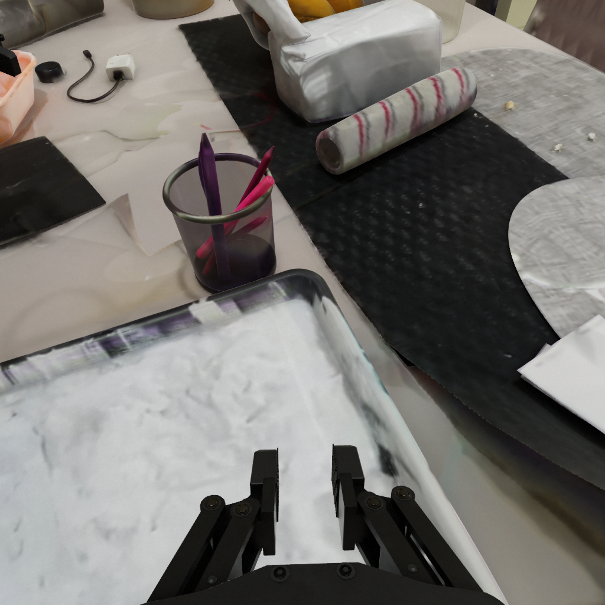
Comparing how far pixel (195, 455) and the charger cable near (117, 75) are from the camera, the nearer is pixel (195, 455).
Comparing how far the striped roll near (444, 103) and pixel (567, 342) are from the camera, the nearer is pixel (567, 342).
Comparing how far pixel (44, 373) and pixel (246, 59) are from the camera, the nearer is pixel (44, 373).
